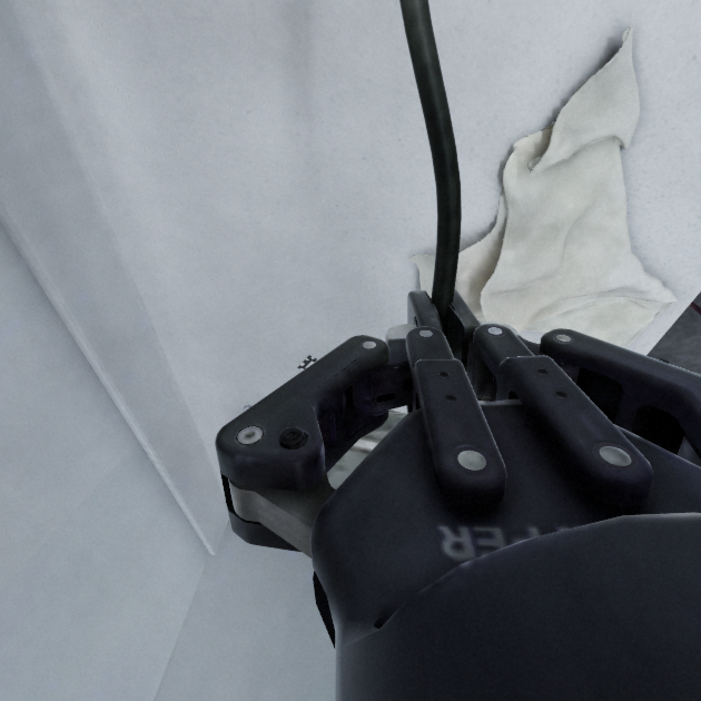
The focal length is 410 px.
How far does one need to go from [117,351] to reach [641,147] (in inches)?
23.32

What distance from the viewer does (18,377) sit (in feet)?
1.35

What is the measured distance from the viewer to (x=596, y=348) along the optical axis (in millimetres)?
118

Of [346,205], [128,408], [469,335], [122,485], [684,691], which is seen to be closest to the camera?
[684,691]

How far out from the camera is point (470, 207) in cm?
36.5

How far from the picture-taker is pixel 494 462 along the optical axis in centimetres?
7.8

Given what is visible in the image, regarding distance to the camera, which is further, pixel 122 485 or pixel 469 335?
pixel 122 485

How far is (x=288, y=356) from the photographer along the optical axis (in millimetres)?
591

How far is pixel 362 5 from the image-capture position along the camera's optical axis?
0.26m

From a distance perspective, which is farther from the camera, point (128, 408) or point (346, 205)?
point (128, 408)

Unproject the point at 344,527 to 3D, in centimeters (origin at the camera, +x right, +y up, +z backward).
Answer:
(-0.1, -2.9, -7.5)

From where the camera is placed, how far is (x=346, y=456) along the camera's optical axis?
1.02 m

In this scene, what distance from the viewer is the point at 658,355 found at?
1.60 metres

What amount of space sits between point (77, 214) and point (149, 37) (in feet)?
0.66

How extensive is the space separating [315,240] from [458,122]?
0.594ft

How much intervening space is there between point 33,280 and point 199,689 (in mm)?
1012

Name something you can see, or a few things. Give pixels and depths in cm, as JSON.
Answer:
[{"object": "black cable", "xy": [447, 167], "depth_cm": 12.8}]

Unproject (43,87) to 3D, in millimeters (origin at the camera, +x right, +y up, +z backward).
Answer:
(-277, 241, -338)
